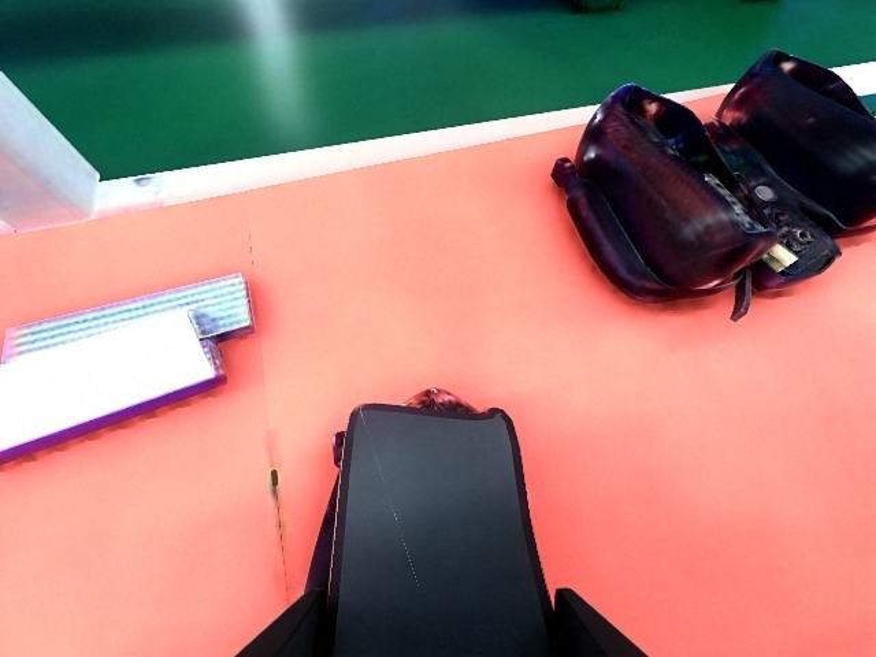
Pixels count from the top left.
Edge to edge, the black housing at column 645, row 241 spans 78 mm.
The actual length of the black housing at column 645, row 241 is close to 117 mm.
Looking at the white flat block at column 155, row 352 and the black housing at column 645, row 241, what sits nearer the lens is the white flat block.
